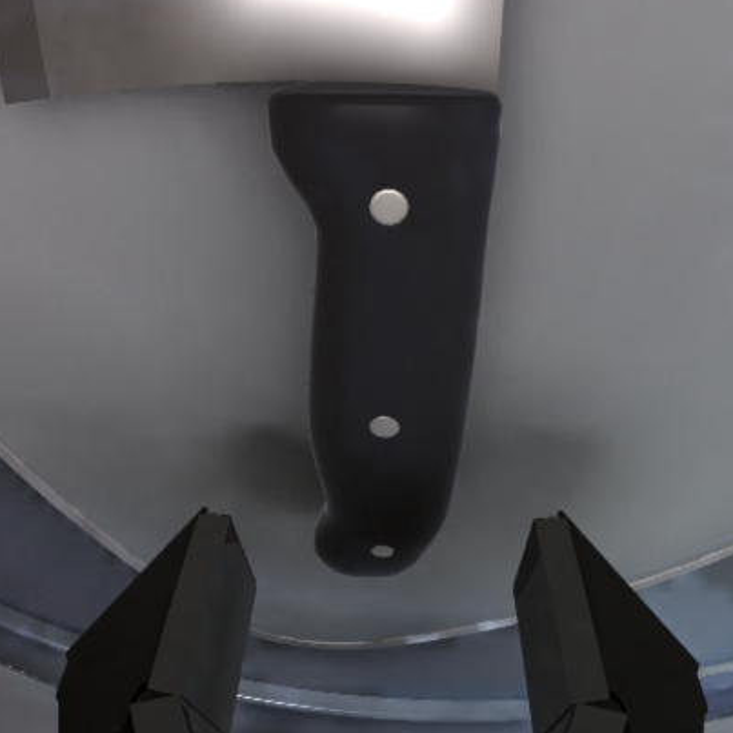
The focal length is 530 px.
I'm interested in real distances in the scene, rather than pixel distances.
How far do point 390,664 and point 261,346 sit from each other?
194mm

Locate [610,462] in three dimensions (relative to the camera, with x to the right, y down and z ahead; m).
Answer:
(0.065, 0.027, 0.129)

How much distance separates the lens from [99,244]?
9.4 centimetres

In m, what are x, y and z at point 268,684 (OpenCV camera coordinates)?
(-0.046, 0.146, 0.209)

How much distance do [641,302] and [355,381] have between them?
0.06 m

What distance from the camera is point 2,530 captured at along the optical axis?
22.6 cm

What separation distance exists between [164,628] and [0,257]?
8.5 centimetres

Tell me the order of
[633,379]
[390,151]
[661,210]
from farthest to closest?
[633,379] > [661,210] > [390,151]

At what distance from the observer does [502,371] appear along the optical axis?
0.359ft

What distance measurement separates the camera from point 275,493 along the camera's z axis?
0.14 meters

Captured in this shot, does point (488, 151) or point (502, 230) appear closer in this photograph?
point (488, 151)

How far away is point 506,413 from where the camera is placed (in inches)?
4.63

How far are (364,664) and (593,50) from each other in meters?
0.25

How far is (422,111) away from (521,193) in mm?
32

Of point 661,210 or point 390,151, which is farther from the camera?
point 661,210

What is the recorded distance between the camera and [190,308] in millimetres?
103

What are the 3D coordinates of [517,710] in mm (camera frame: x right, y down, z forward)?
(70, 173, 216)

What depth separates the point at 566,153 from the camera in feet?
0.26

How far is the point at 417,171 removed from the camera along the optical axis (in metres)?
0.06

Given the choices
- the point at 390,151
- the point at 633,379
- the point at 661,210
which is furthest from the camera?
the point at 633,379

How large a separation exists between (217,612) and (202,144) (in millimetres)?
81

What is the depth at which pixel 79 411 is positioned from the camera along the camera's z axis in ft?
0.42

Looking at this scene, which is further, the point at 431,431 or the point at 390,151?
the point at 431,431
